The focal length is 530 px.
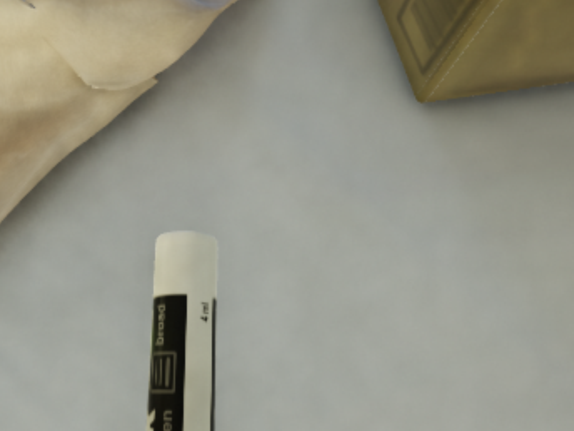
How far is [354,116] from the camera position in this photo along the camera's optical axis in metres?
0.262

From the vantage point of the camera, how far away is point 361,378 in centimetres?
22.9

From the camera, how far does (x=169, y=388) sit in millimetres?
140

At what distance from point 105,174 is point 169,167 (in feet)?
0.097

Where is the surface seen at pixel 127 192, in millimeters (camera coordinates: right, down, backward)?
(-76, -12, -234)

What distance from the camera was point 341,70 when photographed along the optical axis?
269mm

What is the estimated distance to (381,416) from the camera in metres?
0.227

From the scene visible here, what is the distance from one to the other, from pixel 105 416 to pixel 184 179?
0.326 feet

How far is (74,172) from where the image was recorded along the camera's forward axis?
0.232 metres

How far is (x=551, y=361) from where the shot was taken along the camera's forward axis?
24.3 cm

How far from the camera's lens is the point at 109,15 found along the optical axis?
0.654 ft

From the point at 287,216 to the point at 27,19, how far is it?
5.50 inches

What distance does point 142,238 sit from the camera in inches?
9.04

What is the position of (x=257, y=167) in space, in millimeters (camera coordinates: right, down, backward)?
(-18, -25, -247)

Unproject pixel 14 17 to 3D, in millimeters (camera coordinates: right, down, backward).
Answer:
(-112, -80, -187)
